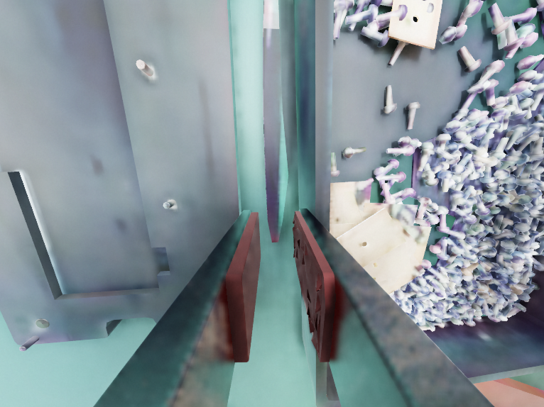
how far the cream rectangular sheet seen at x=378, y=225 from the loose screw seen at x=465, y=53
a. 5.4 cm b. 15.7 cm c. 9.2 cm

c.

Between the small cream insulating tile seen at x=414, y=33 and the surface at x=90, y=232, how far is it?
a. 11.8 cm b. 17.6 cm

b.

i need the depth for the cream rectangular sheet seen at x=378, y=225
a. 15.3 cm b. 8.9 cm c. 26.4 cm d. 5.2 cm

b.

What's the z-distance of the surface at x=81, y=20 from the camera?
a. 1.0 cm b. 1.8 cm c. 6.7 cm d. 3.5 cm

c.

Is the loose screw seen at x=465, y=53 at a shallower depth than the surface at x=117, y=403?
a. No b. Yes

a.

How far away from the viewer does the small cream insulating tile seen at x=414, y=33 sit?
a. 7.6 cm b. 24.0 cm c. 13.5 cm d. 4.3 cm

a.

